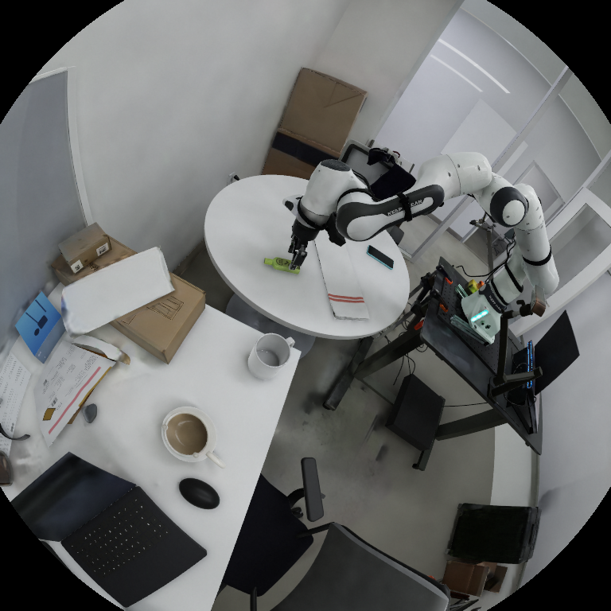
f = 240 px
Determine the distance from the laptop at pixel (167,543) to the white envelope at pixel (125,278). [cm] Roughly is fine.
Approx. 60 cm
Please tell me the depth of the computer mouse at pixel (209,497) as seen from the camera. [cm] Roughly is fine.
Approx. 36 cm
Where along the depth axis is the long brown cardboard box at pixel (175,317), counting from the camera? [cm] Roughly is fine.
Approx. 49 cm
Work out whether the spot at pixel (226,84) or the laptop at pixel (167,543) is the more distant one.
The spot at pixel (226,84)
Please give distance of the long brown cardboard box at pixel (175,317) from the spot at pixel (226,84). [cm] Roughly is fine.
Approx. 103 cm
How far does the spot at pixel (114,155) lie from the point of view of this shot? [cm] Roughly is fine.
Approx. 48 cm
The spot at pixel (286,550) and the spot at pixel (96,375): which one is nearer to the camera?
The spot at pixel (96,375)
